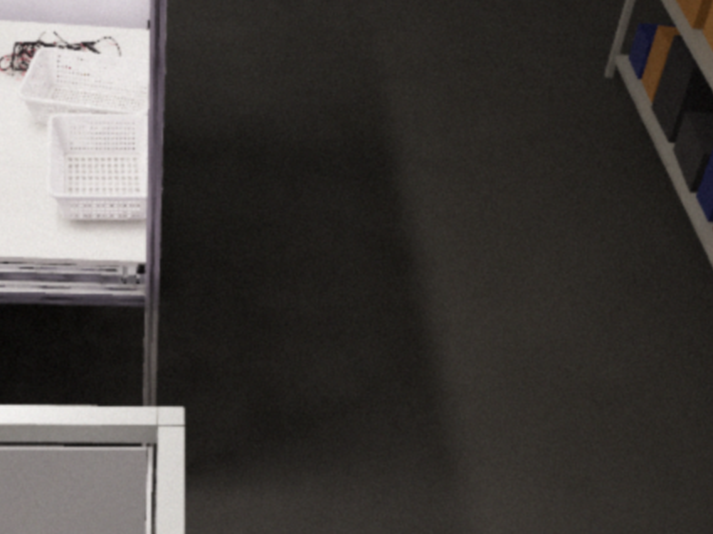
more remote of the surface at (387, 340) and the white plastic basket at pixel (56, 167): The surface at (387, 340).
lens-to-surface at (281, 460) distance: 3.7 m.
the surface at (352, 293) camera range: 4.3 m.
